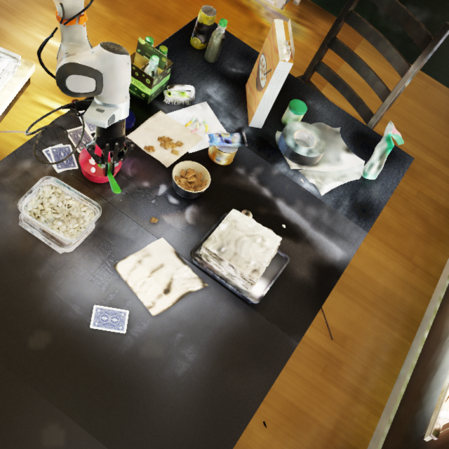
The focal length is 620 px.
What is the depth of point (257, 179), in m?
1.938
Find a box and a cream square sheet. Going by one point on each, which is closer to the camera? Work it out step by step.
Box: pixel (276, 71), depth ≈ 186.1 cm
Cream square sheet: pixel (145, 266), depth ≈ 165.0 cm
Compare the depths: 165.0 < 186.1
Closer: cream square sheet
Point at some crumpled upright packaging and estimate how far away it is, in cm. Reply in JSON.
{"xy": [378, 160], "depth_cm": 201.9}
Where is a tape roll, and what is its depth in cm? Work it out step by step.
Pixel: (290, 130)
Opposite edges: (281, 133), (323, 154)
Span in the image = sqrt((323 - 281)^2 + (154 - 133)^2) = 47 px
True span ≈ 15.2 cm
Distance = focal length * true span / span in the image = 620 * 15.2 / 47 = 200.5 cm
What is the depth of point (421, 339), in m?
2.571
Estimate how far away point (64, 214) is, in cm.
160.0
